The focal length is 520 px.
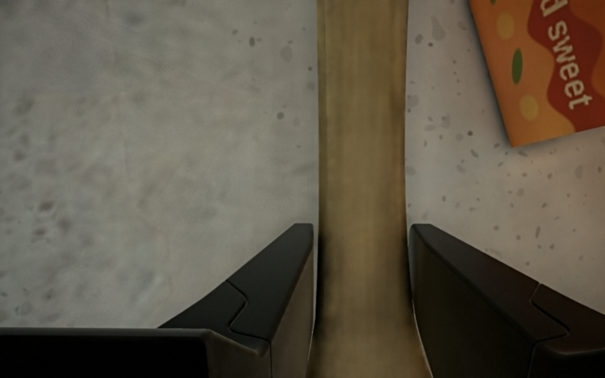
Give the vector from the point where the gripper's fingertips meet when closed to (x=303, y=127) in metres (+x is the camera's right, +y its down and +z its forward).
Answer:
(-0.011, -0.030, 0.036)

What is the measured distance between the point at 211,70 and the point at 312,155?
36 millimetres

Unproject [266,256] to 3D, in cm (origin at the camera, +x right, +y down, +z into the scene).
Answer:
(-0.6, 1.1, 8.7)

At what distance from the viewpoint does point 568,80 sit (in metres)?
0.13

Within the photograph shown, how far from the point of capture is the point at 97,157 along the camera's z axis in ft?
0.44

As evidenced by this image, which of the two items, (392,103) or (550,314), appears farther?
(392,103)

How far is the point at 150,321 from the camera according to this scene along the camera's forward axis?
13.6 cm

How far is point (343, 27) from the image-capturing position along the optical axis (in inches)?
3.94

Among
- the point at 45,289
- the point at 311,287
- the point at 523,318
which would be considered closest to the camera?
the point at 523,318

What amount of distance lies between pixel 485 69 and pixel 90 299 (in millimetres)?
131

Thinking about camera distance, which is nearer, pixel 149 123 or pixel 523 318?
pixel 523 318

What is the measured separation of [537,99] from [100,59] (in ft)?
0.39

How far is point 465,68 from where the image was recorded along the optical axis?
16.0cm

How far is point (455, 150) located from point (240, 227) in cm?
6.8

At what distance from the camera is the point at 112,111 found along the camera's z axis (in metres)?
0.14

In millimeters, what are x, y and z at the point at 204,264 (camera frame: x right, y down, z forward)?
(-26, 20, 139)

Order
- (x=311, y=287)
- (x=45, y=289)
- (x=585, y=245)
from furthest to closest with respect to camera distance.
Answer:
(x=585, y=245) > (x=45, y=289) > (x=311, y=287)

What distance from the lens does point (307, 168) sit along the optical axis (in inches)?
5.79

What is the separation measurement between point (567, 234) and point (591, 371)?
0.13 meters

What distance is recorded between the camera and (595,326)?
6.2 cm

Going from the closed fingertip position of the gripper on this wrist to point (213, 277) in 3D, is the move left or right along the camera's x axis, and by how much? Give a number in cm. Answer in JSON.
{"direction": "left", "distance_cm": 3.5}

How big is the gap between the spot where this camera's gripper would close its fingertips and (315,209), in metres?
0.04

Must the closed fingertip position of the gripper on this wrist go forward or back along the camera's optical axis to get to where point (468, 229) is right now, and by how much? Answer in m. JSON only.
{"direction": "forward", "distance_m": 0.045}

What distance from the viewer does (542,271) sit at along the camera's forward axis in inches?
6.33

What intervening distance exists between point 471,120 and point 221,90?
0.248 ft

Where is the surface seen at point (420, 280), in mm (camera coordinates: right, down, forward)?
(22, 17, 97)
